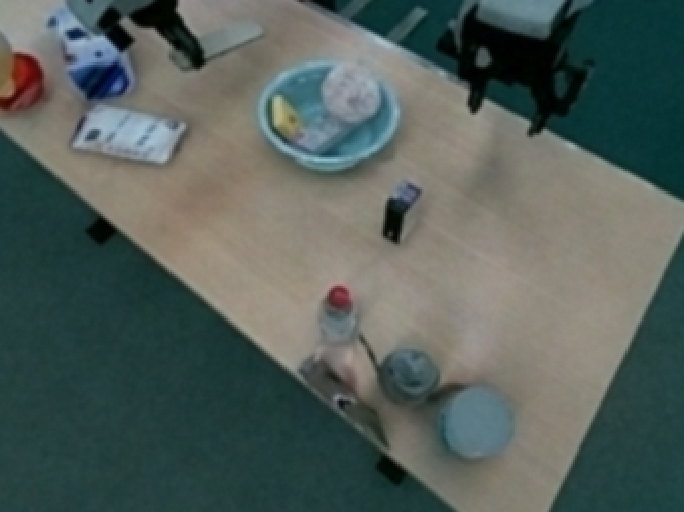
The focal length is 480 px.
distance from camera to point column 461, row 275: 755 mm
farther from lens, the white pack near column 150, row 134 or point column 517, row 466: the white pack near column 150, row 134
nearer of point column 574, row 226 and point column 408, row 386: point column 408, row 386
